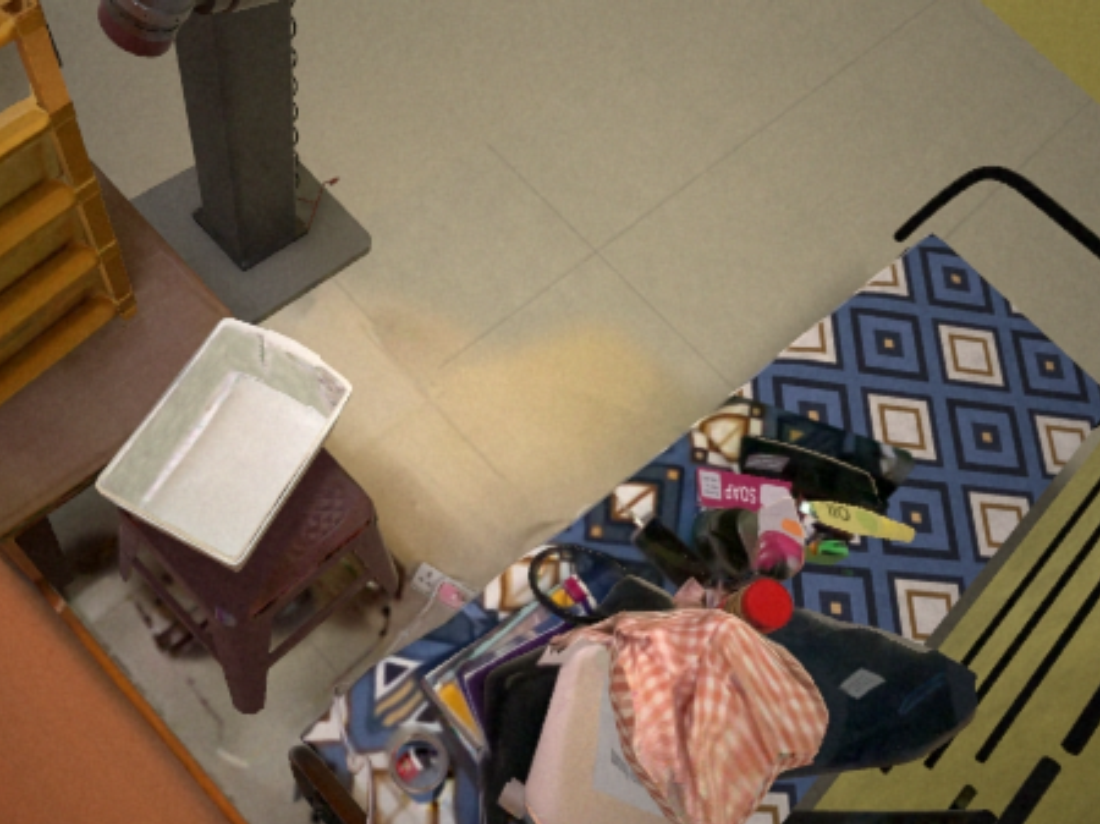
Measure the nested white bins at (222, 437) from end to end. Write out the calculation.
Real span ≈ 35.7 cm
Edge pixels: (163, 527), (289, 337)
Span in the image = sqrt((289 - 163)^2 + (527 - 337)^2) = 228 px
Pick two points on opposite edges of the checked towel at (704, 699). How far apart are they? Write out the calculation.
Real span ≈ 31.3 cm
Edge pixels: (643, 611), (767, 789)
Span in the image = sqrt((767 - 643)^2 + (789 - 611)^2) = 217 px
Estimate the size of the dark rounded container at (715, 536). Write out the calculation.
Real span ≈ 13.0 cm
Edge pixels: (703, 559), (751, 511)
Span in the image = sqrt((751 - 703)^2 + (559 - 511)^2) = 68 px
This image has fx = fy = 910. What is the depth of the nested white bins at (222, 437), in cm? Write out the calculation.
Depth = focal length * real span / span in the image = 910 * 35.7 / 228 = 142.5 cm
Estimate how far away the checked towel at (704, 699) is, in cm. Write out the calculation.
Depth = focal length * real span / span in the image = 910 * 31.3 / 217 = 131.3 cm
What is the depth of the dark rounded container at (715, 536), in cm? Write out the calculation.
Depth = focal length * real span / span in the image = 910 * 13.0 / 68 = 174.0 cm
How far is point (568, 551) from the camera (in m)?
1.676
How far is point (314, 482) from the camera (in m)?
1.525
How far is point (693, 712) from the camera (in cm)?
127.5
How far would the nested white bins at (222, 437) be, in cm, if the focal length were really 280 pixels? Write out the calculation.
Depth = focal length * real span / span in the image = 280 * 35.7 / 228 = 43.8 cm
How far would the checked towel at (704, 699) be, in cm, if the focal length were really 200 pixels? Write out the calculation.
Depth = focal length * real span / span in the image = 200 * 31.3 / 217 = 28.8 cm
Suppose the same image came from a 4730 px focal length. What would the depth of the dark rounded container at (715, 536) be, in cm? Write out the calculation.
Depth = focal length * real span / span in the image = 4730 * 13.0 / 68 = 904.3 cm
